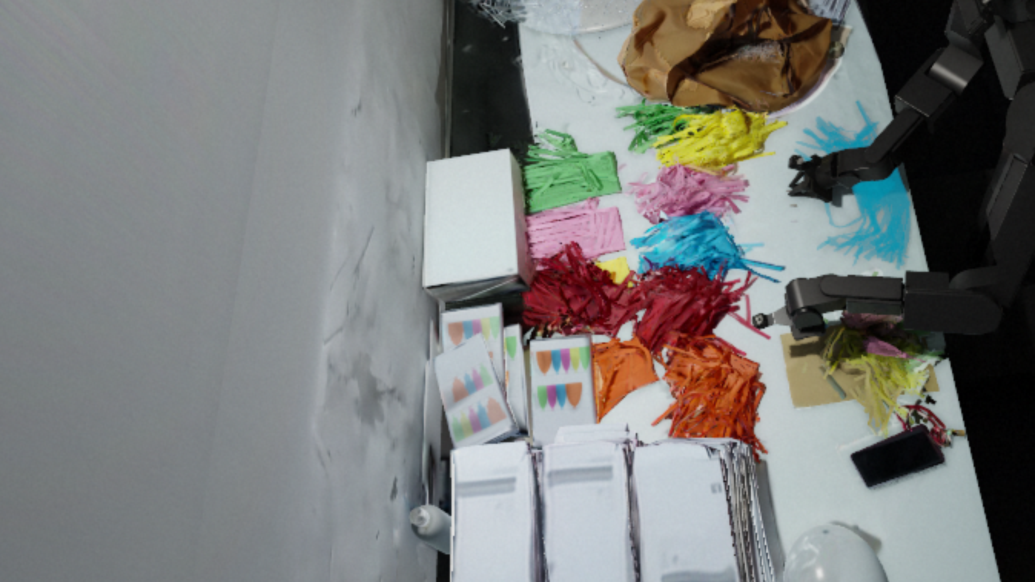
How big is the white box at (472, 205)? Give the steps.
Physical size ≈ 36.2 cm
Edge pixels: (469, 155), (478, 297)
Apparent size = √((478 − 469)² + (297 − 155)²) = 142 px
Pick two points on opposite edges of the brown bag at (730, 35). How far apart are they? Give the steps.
Physical size ≈ 50.4 cm
Edge pixels: (631, 30), (830, 42)
Apparent size = √((830 − 631)² + (42 − 30)²) = 199 px
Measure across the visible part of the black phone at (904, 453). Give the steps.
Physical size ≈ 19.2 cm
Edge pixels: (856, 471), (945, 438)
Apparent size = √((945 − 856)² + (471 − 438)²) = 95 px
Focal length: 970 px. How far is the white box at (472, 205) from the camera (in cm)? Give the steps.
Depth = focal length × physical size ÷ apparent size = 970 × 36.2 ÷ 142 = 247.3 cm
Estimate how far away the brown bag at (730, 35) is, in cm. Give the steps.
Depth = focal length × physical size ÷ apparent size = 970 × 50.4 ÷ 199 = 245.7 cm
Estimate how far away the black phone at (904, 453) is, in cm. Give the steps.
Depth = focal length × physical size ÷ apparent size = 970 × 19.2 ÷ 95 = 196.0 cm
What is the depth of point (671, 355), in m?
2.200
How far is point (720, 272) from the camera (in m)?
2.261
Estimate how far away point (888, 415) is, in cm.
201.4
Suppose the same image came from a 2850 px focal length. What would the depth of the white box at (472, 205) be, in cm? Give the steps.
Depth = focal length × physical size ÷ apparent size = 2850 × 36.2 ÷ 142 = 726.5 cm
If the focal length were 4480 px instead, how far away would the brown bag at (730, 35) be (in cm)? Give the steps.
Depth = focal length × physical size ÷ apparent size = 4480 × 50.4 ÷ 199 = 1134.6 cm
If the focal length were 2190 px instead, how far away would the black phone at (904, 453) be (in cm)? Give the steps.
Depth = focal length × physical size ÷ apparent size = 2190 × 19.2 ÷ 95 = 442.6 cm
